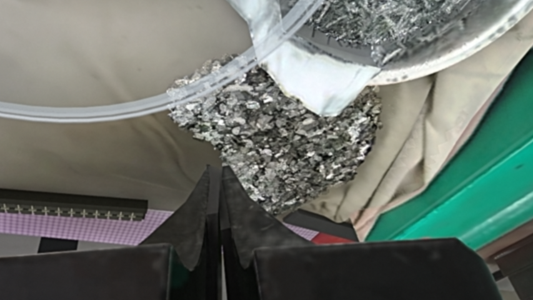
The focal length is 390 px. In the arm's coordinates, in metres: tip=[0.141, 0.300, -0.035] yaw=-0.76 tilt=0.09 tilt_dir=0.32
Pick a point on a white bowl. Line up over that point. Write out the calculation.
White bowl: at (413, 56)
Where the gripper would land: (206, 62)
Offset right in the image ≈ 0.096 m
Offset up in the image ≈ 0.005 m
Image right, in the arm's axes = (cos(yaw), sin(yaw)) = (cos(-0.76), sin(-0.76)) = (0.725, -0.689)
Image up, in the arm's axes = (-sin(yaw), cos(yaw)) = (0.689, 0.725)
Move = offset right · image right + offset up · image up = 0.096 · (0.725, -0.689) + 0.005 · (0.689, 0.725) = (0.073, -0.063) m
Target = tip + move = (0.141, 0.300) + (0.073, -0.063) = (0.214, 0.237) m
Distance to move = √(0.073² + (-0.063)²) = 0.096 m
Lined up before moving (within 0.02 m)? 0.096 ≥ 0.02, so no
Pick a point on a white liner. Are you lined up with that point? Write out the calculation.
White liner: at (338, 73)
Where the gripper would land: (206, 62)
Offset right in the image ≈ 0.058 m
Offset up in the image ≈ 0.004 m
Image right, in the arm's axes = (cos(yaw), sin(yaw)) = (cos(-0.76), sin(-0.76)) = (0.725, -0.689)
Image up, in the arm's axes = (-sin(yaw), cos(yaw)) = (0.689, 0.725)
Move = offset right · image right + offset up · image up = 0.058 · (0.725, -0.689) + 0.004 · (0.689, 0.725) = (0.045, -0.037) m
Target = tip + move = (0.141, 0.300) + (0.045, -0.037) = (0.186, 0.263) m
Distance to move = √(0.045² + (-0.037)²) = 0.058 m
Lined up (within 0.02 m)? 0.058 ≥ 0.02, so no
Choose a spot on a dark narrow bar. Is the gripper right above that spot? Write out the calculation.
Dark narrow bar: at (110, 208)
Where the gripper would land: (206, 62)
Offset right in the image ≈ -0.068 m
Offset up in the image ≈ -0.104 m
Image right, in the arm's axes = (cos(yaw), sin(yaw)) = (cos(-0.76), sin(-0.76)) = (0.725, -0.689)
Image up, in the arm's axes = (-sin(yaw), cos(yaw)) = (0.689, 0.725)
Move = offset right · image right + offset up · image up = -0.068 · (0.725, -0.689) + (-0.104) · (0.689, 0.725) = (-0.121, -0.029) m
Target = tip + move = (0.141, 0.300) + (-0.121, -0.029) = (0.020, 0.271) m
Distance to move = √((-0.121)² + (-0.029)²) = 0.124 m
Lined up (within 0.02 m)? 0.124 ≥ 0.02, so no
